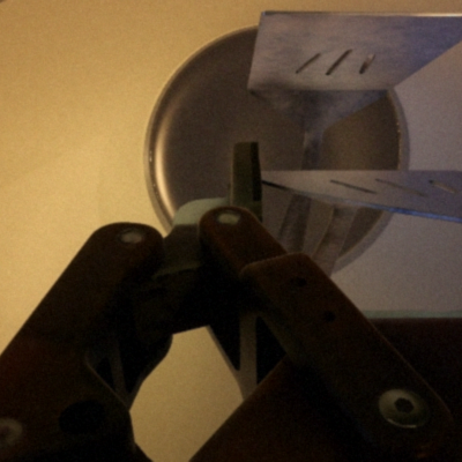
What's the distance between the gripper's fingertips and the metal utensil?
I'd put it at 3.6 cm.

